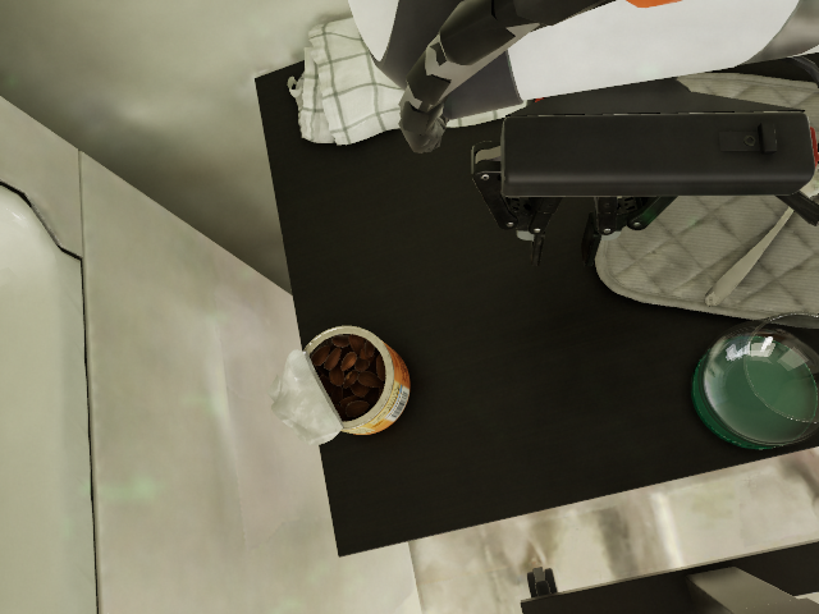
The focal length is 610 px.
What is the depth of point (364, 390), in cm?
50.7
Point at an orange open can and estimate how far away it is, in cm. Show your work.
Location: (287, 390)
Endpoints: (295, 434), (386, 344)
Span in pixels = √((386 - 295)² + (434 - 344)²) = 128 px
Real span ≈ 10.4 cm
Distance from the camera = focal length · real span / span in pixels = 610 · 10.4 / 128 = 49.6 cm
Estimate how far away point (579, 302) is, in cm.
52.9
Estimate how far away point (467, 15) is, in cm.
10.7
